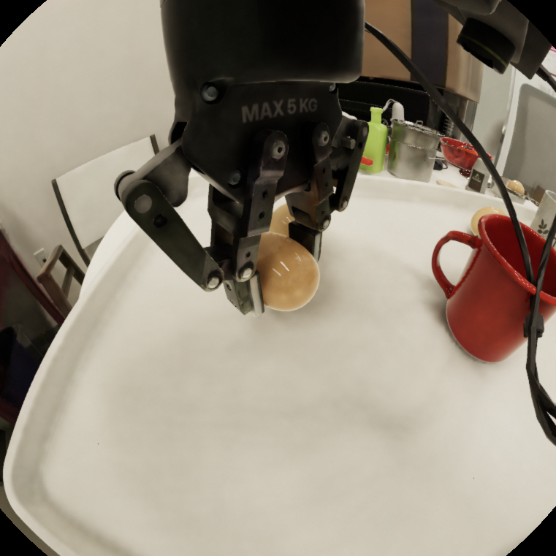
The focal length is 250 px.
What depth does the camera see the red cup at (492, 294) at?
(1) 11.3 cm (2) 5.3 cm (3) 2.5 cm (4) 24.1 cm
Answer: (1) 11.3 cm
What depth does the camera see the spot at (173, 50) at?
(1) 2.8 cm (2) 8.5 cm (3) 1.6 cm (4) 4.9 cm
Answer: (4) 4.9 cm
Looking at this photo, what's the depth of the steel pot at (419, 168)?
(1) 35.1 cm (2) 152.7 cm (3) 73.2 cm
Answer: (1) 35.1 cm
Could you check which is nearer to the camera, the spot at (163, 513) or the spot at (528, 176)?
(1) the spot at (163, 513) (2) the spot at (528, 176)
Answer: (1) the spot at (163, 513)
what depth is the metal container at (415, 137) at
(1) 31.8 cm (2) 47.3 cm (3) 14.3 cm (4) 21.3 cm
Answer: (1) 31.8 cm
